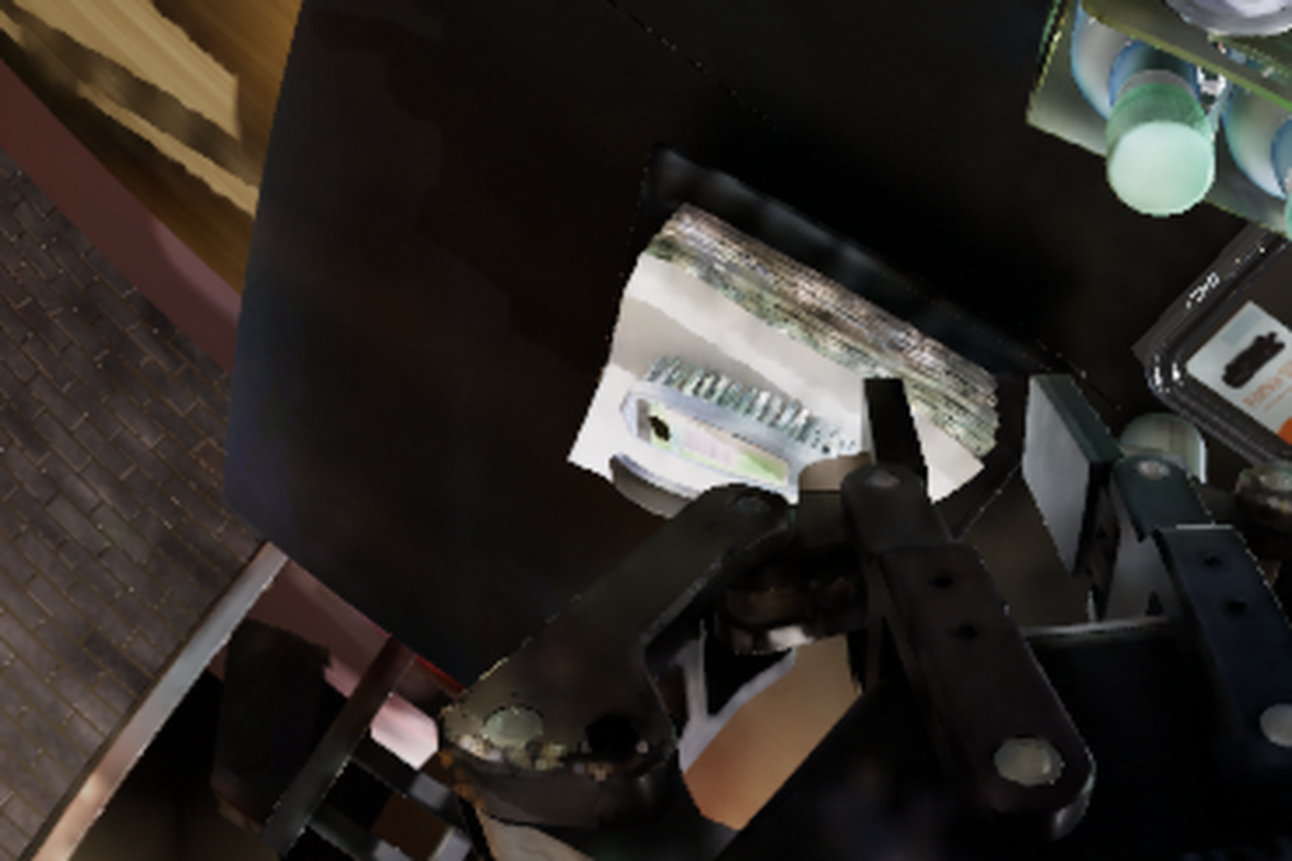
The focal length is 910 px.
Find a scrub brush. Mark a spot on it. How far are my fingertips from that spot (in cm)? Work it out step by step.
Where the fingertips would meet: pixel (961, 424), depth ≈ 17.0 cm
Scrub brush: pixel (691, 439), depth ≈ 39.4 cm
Forward = object depth - fingertip depth = 39.4 - 17.0 = 22.4 cm
Right of the fingertips ≈ -7.4 cm
Down from the fingertips ≈ 3.7 cm
Distance = √(forward² + right² + down²) = √(22.4² + (-7.4)² + 3.7²) = 23.9 cm
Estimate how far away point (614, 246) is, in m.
0.490
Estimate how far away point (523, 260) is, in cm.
52.1
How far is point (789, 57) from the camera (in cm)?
39.0
